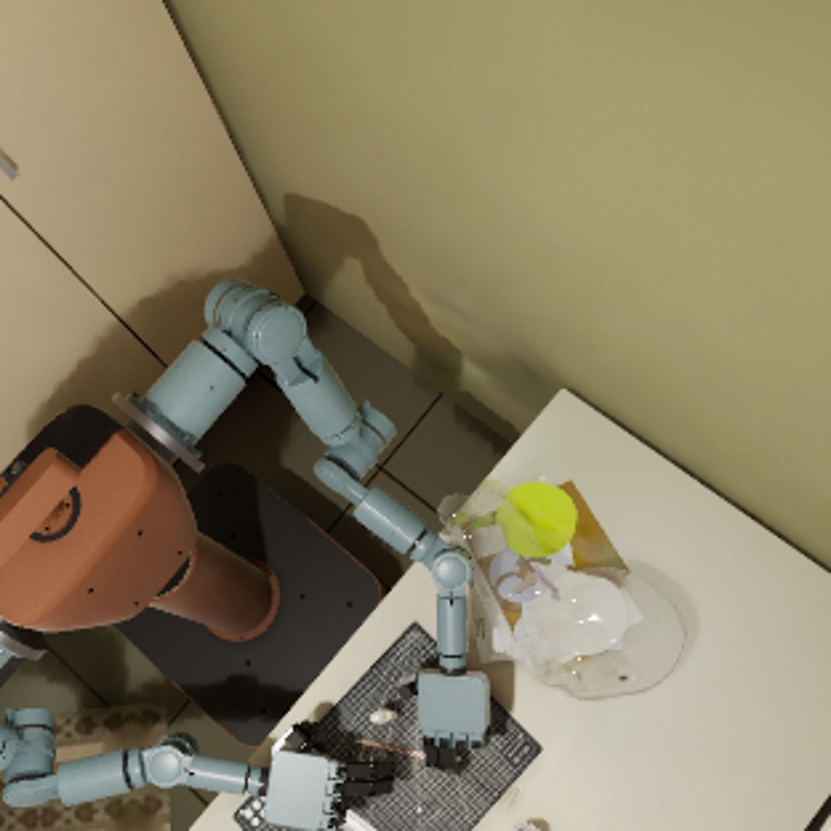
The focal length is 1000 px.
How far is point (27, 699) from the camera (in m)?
2.548
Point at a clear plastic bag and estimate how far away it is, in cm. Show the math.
Pixel: (608, 605)
Edge pixels: (479, 491), (644, 690)
Apparent span = sqrt((644 - 479)^2 + (690 - 491)^2) = 259 px
Actual span ≈ 43.2 cm
Depth = focal length * actual span / apparent span = 1000 * 43.2 / 259 = 166.8 cm
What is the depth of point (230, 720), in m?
2.180
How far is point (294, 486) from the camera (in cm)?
262.7
